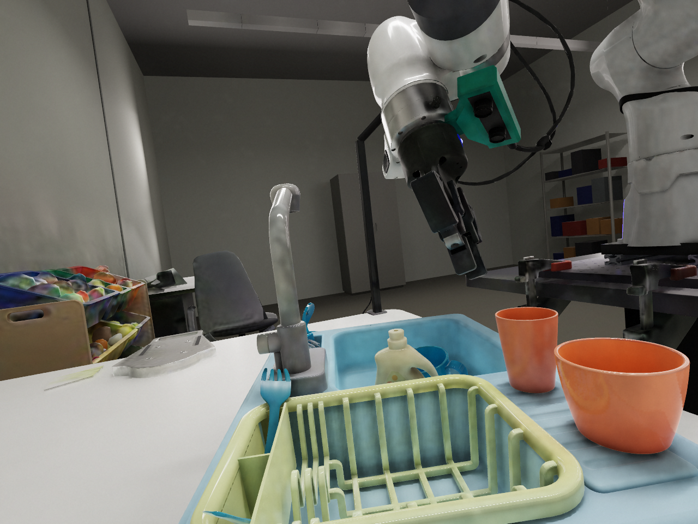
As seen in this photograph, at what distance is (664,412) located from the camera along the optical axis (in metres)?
0.17

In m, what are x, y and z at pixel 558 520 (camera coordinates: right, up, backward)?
(0.086, -0.106, -0.149)

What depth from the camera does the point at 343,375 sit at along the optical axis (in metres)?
0.49

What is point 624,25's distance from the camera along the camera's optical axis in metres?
0.60

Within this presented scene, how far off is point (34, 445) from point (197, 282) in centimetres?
162.1

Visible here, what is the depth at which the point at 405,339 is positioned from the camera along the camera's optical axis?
33.2 centimetres

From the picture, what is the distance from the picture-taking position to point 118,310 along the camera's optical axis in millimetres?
1690

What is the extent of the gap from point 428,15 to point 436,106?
0.289 feet

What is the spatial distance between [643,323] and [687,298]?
2.12 inches

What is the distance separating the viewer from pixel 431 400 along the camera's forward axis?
287mm

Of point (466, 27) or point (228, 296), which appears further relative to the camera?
point (228, 296)

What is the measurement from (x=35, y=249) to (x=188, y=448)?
1.64m

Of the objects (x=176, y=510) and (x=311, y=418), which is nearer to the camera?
(x=311, y=418)

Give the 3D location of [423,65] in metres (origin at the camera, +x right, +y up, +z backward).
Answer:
(0.091, 0.240, -0.443)

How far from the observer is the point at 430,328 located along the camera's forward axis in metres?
0.50

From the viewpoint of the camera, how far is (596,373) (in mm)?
177

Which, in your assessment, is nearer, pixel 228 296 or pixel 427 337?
pixel 427 337
